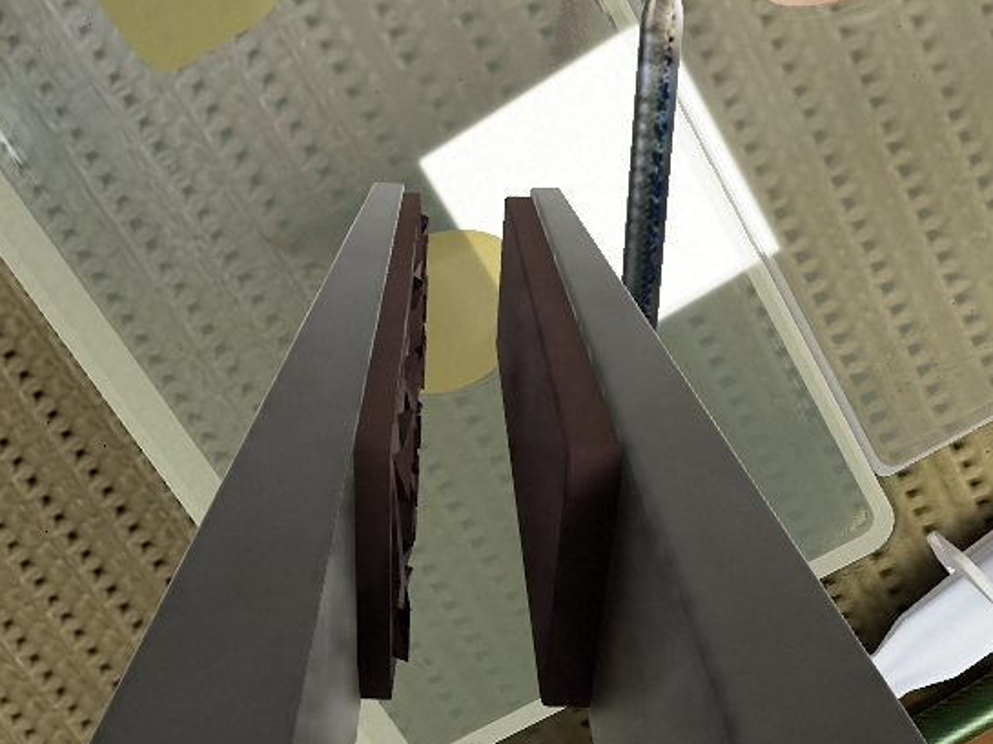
Prompt: how far in front of the tool tip is the spot at [656, 245], along the approach
Measure in centimeters. No need to be exact.
Response: 2 centimetres.

Prompt: How far to the left or right of where the gripper is pointing is the spot at [656, 245] in centimeters? No need to be exact.
Response: 3 centimetres right.

